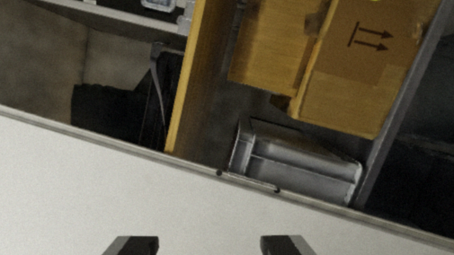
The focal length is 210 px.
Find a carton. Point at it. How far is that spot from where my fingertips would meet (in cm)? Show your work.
Where the fingertips would meet: pixel (209, 251), depth: about 8.1 cm
Carton: pixel (289, 22), depth: about 51.5 cm
Forward = object depth - fingertip depth = 51.5 - 8.1 = 43.4 cm
Right of the fingertips: about 19.2 cm
Down from the fingertips: about -31.2 cm
Total distance = sqrt(forward^2 + right^2 + down^2) = sqrt(43.4^2 + 19.2^2 + (-31.2)^2) = 56.8 cm
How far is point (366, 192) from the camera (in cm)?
50.9
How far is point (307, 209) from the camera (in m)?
0.49
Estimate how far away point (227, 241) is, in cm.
53.8
